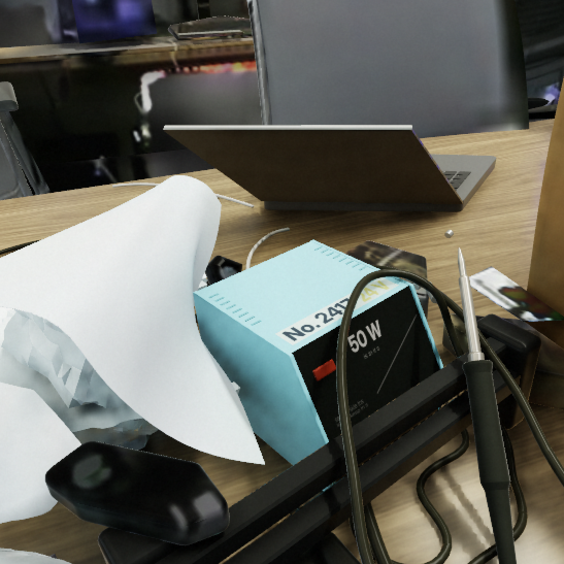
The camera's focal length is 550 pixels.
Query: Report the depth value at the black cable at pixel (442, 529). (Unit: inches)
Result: 11.9 inches
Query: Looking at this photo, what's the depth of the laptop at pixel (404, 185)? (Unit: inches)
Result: 25.6 inches
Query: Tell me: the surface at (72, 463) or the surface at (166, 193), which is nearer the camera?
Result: the surface at (72, 463)
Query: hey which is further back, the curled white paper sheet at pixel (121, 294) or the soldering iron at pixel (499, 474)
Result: the soldering iron
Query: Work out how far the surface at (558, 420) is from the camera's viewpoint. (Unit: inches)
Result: 14.8 inches
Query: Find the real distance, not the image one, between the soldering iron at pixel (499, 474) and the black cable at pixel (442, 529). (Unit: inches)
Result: 1.9 inches
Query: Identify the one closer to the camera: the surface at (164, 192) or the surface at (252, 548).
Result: the surface at (252, 548)
